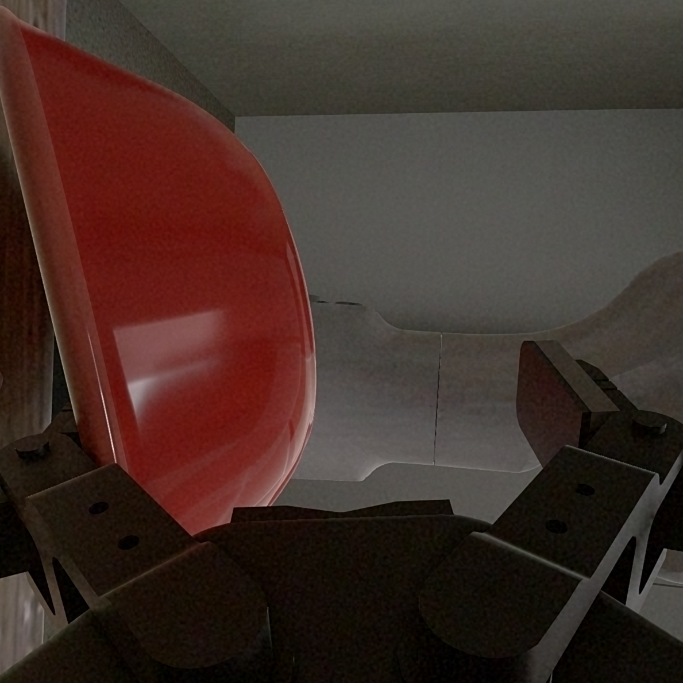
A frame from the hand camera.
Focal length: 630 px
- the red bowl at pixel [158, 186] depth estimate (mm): 118
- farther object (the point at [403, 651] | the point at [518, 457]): point at [518, 457]
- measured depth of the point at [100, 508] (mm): 81
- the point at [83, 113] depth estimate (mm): 114
